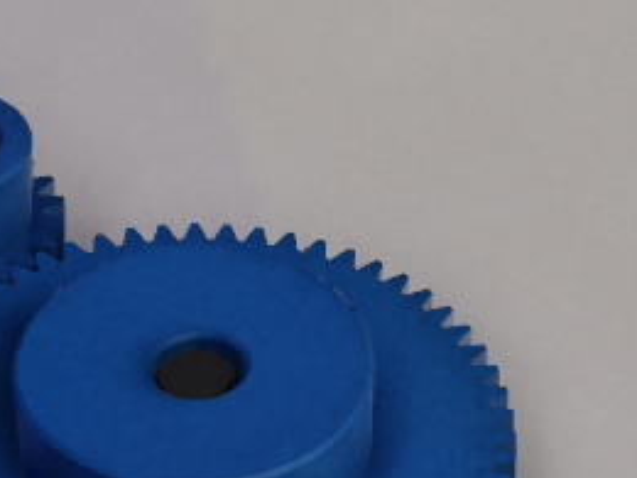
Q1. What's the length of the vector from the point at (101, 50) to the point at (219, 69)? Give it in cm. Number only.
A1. 1.3

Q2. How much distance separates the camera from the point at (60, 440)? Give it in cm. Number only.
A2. 58.4

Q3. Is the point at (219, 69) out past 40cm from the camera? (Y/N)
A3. Y

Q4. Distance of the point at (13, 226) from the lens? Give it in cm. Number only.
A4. 61.8

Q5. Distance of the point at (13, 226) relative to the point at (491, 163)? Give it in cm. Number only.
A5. 5.5

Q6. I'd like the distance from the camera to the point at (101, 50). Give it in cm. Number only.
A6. 65.8

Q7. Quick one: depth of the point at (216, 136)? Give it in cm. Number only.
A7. 64.8

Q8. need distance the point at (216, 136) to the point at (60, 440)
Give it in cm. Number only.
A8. 7.1

